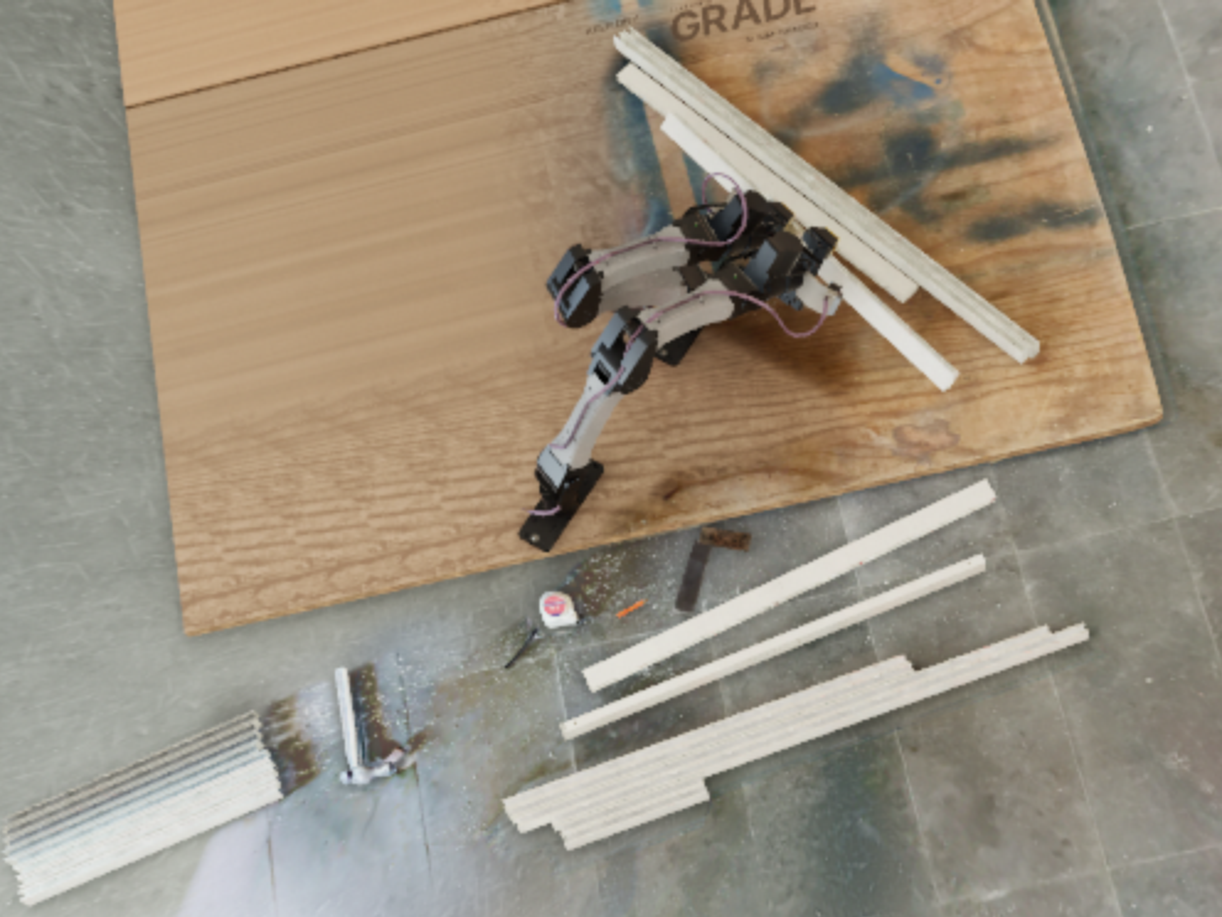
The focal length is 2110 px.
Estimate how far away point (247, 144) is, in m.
4.34
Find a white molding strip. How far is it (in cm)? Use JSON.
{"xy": [942, 368], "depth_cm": 379.8}
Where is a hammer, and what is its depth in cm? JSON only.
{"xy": [351, 745], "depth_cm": 380.8}
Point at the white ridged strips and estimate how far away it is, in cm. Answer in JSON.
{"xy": [149, 829], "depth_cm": 380.1}
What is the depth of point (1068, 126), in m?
4.05
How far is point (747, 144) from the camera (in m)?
4.12
